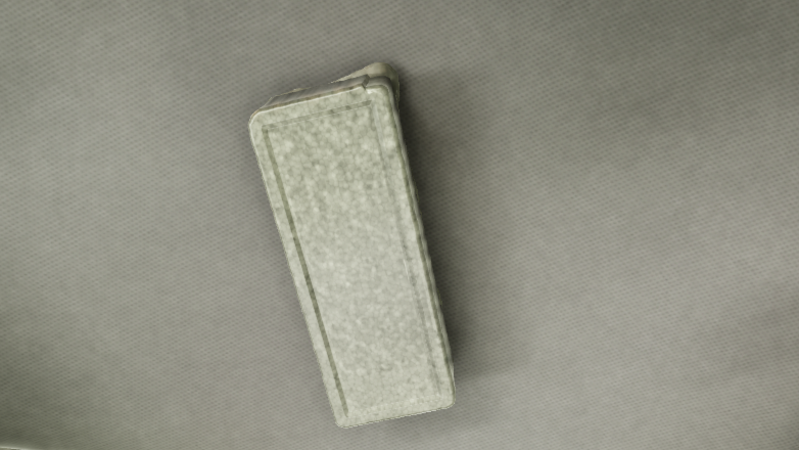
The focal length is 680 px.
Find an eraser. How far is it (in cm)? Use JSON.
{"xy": [313, 178], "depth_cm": 23.3}
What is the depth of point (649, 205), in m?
0.262
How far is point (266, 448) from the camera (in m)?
0.312
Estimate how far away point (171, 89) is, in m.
0.250
